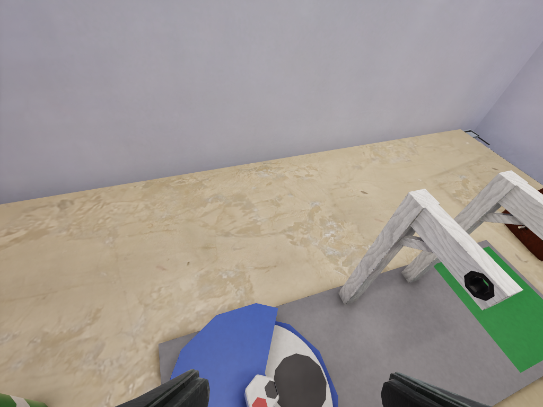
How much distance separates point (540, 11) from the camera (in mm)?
541

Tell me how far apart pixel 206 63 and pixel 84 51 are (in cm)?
14.7

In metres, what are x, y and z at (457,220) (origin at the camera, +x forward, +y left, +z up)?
(0.299, -0.211, -0.019)

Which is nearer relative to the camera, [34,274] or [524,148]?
[34,274]

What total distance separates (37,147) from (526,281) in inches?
30.09

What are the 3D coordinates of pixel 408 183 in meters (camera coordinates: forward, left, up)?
(0.560, -0.290, 0.043)

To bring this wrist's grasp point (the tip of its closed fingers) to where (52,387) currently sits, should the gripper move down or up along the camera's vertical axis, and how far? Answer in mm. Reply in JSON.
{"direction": "down", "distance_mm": 131}

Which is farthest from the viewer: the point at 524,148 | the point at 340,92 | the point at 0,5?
the point at 524,148

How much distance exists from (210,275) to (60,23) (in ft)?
1.145

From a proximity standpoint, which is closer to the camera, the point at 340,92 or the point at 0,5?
the point at 0,5

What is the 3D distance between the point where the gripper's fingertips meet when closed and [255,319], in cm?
20.8

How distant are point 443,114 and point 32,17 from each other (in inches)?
31.35

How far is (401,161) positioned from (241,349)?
53.6cm

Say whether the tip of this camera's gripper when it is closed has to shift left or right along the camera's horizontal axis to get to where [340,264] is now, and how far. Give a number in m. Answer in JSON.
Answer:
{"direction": "right", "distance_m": 0.098}

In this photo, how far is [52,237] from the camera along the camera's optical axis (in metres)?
0.386

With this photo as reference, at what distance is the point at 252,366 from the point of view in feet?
0.847

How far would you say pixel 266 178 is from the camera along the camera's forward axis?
52.2 cm

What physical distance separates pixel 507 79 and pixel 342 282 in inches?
27.76

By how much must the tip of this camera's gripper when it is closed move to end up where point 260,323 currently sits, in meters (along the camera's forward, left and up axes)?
(0.193, 0.020, -0.071)

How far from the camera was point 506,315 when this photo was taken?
369 millimetres

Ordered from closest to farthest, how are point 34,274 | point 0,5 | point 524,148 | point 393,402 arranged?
point 393,402 → point 0,5 → point 34,274 → point 524,148

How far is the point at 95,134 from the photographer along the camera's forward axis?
397 mm

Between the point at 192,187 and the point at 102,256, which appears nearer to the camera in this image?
the point at 102,256

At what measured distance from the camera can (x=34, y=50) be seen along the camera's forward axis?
30.5cm

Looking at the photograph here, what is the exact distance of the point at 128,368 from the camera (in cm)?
29.0

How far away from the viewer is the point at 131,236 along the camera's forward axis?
40.2 cm

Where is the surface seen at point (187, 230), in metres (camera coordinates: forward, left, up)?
(0.419, 0.134, -0.043)
